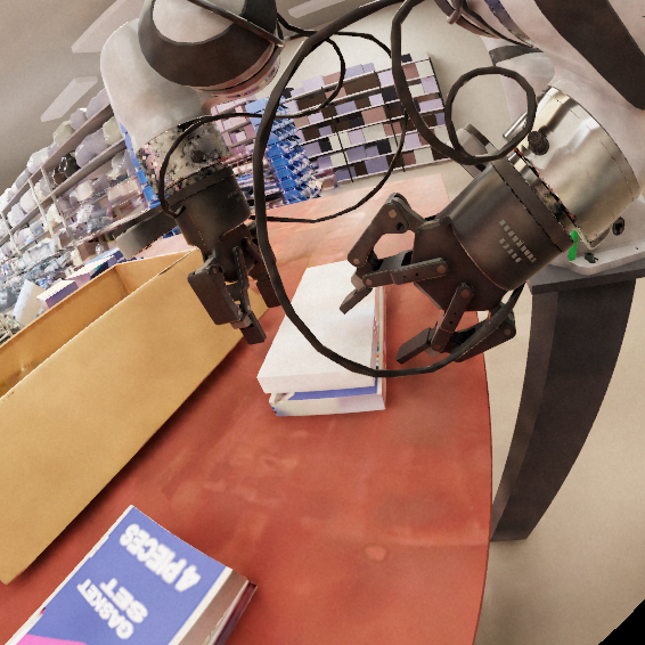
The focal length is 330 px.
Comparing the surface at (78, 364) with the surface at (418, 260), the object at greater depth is the surface at (78, 364).
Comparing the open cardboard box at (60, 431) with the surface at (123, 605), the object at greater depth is the open cardboard box at (60, 431).
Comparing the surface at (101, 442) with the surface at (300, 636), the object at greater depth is the surface at (101, 442).
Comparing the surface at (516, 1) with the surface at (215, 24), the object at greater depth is the surface at (215, 24).
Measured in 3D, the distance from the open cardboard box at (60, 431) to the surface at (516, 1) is 43 cm.
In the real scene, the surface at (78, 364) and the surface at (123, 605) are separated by 24 cm, point to point.
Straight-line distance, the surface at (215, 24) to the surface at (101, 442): 35 cm.
